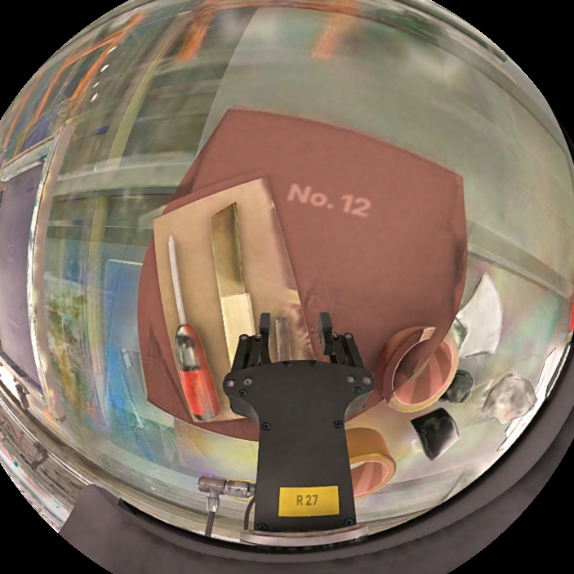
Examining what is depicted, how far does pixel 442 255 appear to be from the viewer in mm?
202

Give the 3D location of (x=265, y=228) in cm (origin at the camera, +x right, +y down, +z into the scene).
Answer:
(-2.1, -5.9, 22.0)

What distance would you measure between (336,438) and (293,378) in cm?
4.4

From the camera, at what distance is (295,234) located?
0.22 metres

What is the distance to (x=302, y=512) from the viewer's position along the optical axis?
0.06 meters

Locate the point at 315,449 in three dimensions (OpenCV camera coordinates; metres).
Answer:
(0.014, 0.076, 0.087)

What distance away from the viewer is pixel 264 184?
0.22 meters

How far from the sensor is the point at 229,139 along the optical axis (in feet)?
0.70

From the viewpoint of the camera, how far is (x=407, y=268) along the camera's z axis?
21.7 cm

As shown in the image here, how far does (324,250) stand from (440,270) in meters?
0.13

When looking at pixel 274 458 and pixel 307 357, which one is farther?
pixel 307 357

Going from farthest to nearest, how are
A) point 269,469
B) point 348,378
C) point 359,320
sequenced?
1. point 359,320
2. point 348,378
3. point 269,469

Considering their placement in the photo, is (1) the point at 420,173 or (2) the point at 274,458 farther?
(1) the point at 420,173

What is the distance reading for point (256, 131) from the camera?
211mm

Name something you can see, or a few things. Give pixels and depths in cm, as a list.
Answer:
- white scrap (479, 307): 23.1 cm
- pale tape roll (416, 398): 20.6 cm
- two-tone strip (235, 313): 22.3 cm
- narrow flat strip (279, 327): 22.3 cm
- reddish-brown sheet (367, 253): 22.5 cm

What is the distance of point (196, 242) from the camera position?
0.726 ft

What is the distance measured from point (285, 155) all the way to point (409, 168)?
0.14 m

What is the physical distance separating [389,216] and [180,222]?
0.737ft
